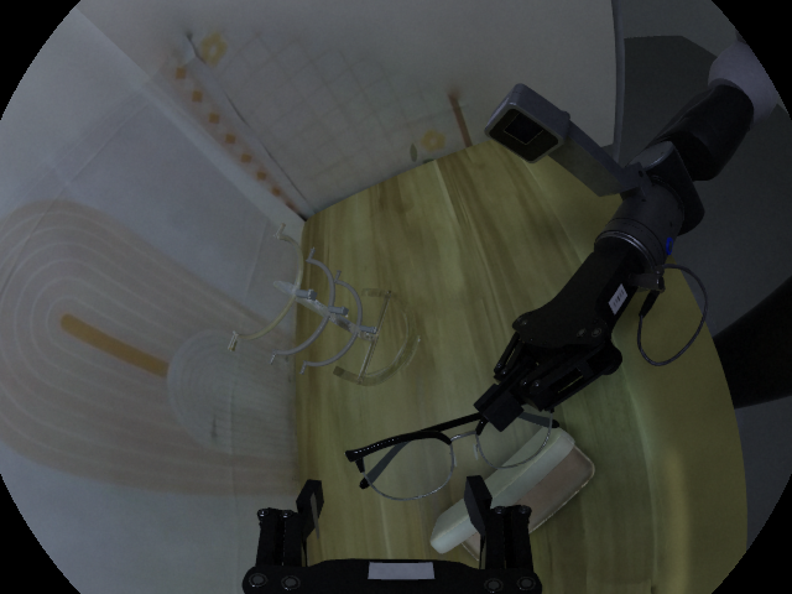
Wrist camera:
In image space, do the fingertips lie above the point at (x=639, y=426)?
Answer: No.
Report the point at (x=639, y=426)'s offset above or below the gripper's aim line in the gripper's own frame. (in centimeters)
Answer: The up/down move of the end effector in its own frame that lines it up with the point at (x=639, y=426) is 4.7 cm down.
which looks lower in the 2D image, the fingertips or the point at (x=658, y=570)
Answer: In the 2D image, the point at (x=658, y=570) appears lower than the fingertips.
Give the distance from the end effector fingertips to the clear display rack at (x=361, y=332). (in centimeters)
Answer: About 26.2 cm straight-line.
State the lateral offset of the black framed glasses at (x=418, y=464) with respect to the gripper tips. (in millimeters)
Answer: Roughly 15 mm to the right.
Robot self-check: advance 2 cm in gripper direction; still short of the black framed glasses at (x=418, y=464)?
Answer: yes
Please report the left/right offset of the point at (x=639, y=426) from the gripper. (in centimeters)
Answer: I'd say 26.3 cm to the right.
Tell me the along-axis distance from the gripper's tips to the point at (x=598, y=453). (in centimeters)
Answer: Roughly 10.9 cm ahead of the tips.
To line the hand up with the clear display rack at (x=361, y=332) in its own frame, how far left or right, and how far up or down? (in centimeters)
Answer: The gripper should go 4.2 cm to the left and 4.2 cm up.
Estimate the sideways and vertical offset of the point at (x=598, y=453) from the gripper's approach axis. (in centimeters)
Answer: Aligning the claw with the point at (x=598, y=453) in the tool frame takes 21.6 cm to the right and 7.4 cm down.
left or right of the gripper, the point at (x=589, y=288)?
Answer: The answer is right.
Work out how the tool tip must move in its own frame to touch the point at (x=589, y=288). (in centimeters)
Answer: The fingertips will meet the point at (x=589, y=288) after a gripper-frame move of 12.3 cm to the right, 9.9 cm up and 4.0 cm forward.
